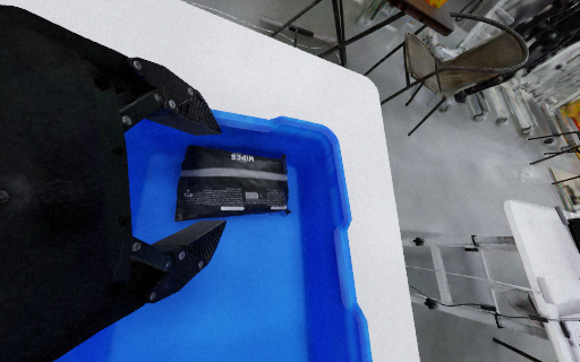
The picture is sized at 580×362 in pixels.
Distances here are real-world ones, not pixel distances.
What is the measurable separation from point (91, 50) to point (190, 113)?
5.5cm

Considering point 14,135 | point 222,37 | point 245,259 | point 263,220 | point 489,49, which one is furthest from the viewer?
point 489,49

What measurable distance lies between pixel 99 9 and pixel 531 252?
111.2 cm

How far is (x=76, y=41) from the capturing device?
0.067m

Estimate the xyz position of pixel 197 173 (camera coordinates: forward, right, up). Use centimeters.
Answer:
(20.0, -10.0, 0.8)

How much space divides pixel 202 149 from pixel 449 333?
1.842m

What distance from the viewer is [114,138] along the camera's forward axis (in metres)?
0.061

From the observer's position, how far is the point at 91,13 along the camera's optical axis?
0.243 meters

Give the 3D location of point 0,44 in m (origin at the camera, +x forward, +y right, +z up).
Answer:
(0.039, -0.061, 0.029)

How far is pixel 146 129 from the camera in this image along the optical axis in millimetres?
183

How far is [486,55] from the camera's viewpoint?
1222 millimetres

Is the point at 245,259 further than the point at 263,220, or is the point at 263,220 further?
the point at 263,220

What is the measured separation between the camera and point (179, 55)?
0.270 meters

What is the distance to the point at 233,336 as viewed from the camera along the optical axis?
0.192m

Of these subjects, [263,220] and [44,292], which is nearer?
[44,292]

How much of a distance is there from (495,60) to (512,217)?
4.035 ft

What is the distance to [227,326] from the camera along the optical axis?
19.3cm

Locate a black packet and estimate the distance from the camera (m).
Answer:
(229, 189), 0.201 m
